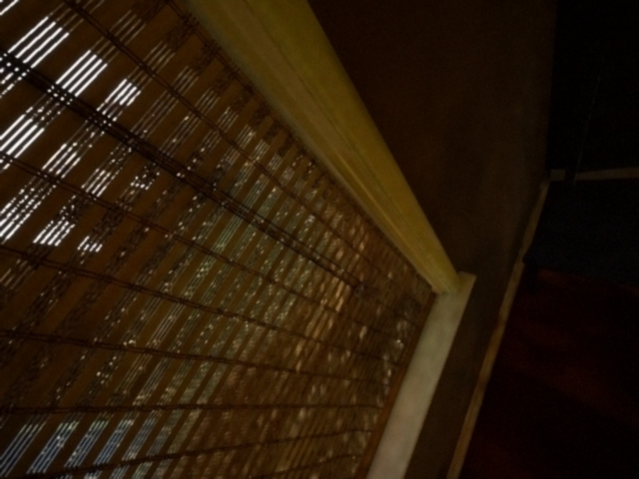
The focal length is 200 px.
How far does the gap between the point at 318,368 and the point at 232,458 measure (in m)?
0.145

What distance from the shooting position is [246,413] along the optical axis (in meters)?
0.253

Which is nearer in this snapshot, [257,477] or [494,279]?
[257,477]

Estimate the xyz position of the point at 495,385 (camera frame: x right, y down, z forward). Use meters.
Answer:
(0.945, 0.784, 1.071)

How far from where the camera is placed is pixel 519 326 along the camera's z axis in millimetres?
1121

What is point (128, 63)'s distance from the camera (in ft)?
0.464

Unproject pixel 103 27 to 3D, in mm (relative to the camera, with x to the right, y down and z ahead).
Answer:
(-143, -140, 132)

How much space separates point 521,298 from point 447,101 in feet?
4.536

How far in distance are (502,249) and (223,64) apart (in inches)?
46.46

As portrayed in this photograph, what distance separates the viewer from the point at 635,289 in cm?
94.2

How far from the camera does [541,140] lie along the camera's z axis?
3.466ft

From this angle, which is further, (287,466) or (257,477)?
(287,466)

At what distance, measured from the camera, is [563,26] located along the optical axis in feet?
2.657

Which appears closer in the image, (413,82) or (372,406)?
(413,82)

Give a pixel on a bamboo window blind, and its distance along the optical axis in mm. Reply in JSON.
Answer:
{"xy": [284, 427], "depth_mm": 298}

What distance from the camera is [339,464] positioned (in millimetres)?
405

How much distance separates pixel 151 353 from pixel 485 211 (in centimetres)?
83.9

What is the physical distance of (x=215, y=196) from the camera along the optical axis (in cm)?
18.8
